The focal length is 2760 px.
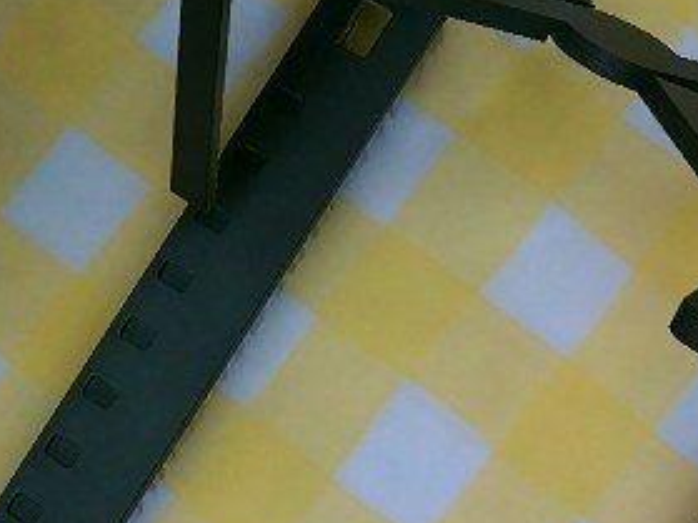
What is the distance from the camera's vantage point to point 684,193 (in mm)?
651

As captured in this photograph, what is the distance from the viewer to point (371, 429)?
2.146 feet

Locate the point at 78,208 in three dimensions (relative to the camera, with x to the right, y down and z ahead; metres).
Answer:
(-0.066, -0.013, 0.678)

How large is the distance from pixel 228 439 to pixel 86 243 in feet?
0.20

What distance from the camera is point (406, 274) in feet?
2.17

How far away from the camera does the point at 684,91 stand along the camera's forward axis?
555mm

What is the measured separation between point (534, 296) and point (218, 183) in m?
0.08

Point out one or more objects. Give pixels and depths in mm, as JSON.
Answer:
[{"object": "black laptop stand", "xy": [71, 471], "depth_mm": 657}]

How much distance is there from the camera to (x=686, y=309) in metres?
0.43

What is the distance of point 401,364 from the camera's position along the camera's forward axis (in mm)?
656

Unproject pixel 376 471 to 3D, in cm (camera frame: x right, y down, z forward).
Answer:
(0.6, 4.9, 65.2)

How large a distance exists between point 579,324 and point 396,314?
0.04 m

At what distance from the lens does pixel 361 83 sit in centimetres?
66.3

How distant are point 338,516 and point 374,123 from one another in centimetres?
9.4

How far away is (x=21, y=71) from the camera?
68.8 cm
